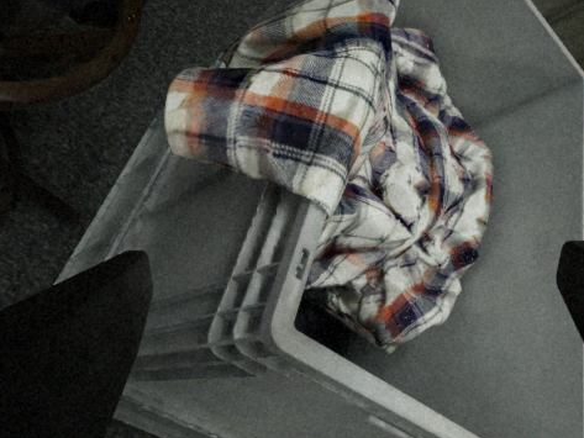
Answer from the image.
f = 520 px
closest to lens, pixel <532, 376> or pixel <152, 31>: pixel <532, 376>
direct distance pixel <152, 31>–the plaid shirt near <392, 239>: 89 cm
measured depth of the plaid shirt near <392, 239>: 56 cm
depth at pixel <269, 248>: 37 cm
